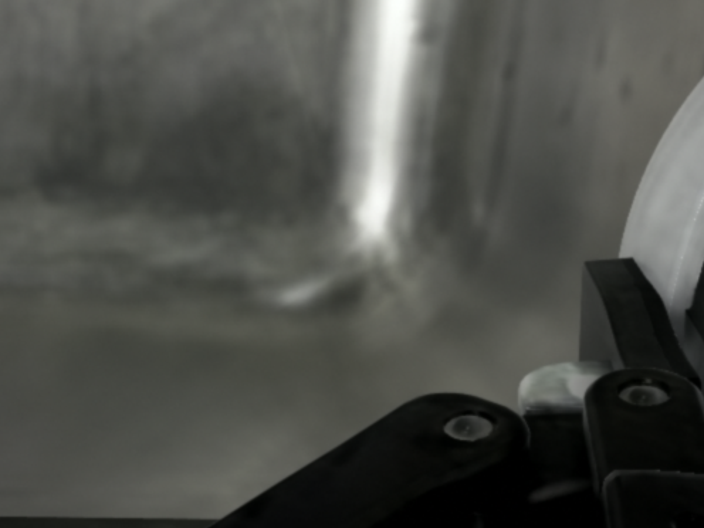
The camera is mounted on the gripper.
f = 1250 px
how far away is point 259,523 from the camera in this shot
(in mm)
Estimated at 107 mm.
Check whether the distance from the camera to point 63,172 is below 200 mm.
No.
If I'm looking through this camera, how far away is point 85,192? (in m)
About 0.329 m from the camera.
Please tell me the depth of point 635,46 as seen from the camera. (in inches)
Its depth is about 9.9 in.
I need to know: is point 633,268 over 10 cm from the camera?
Yes.
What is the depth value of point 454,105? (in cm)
About 33.1 cm from the camera.
